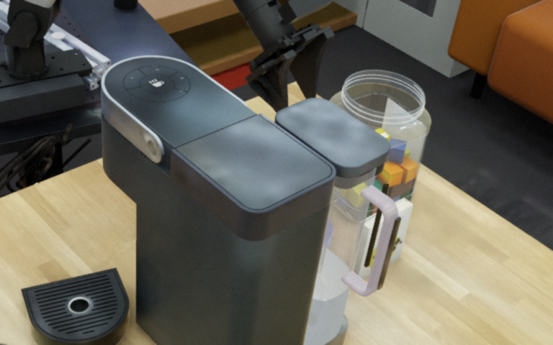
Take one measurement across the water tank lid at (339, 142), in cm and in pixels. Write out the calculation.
Physical size ≈ 12.5 cm
Edges: (286, 107), (382, 171)
Apparent size = √((382 - 286)² + (171 - 107)²) = 115 px
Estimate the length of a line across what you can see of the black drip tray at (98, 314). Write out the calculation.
Physical size ≈ 11.9 cm
Edges: (28, 325), (128, 303)
Apparent size = √((128 - 28)² + (325 - 303)²) = 102 px
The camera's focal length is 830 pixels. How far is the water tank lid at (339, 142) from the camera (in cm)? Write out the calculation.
Distance = focal length · physical size / apparent size = 830 · 12.5 / 115 = 90.2 cm
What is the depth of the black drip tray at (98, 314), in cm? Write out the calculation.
Distance = focal length · physical size / apparent size = 830 · 11.9 / 102 = 96.8 cm
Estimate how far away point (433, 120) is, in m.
2.840
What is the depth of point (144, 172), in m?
0.872
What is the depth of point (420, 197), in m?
1.296
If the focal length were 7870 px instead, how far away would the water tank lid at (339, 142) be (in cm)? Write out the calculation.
Distance = focal length · physical size / apparent size = 7870 · 12.5 / 115 = 855.4 cm
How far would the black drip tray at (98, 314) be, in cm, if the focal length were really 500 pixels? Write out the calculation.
Distance = focal length · physical size / apparent size = 500 · 11.9 / 102 = 58.3 cm
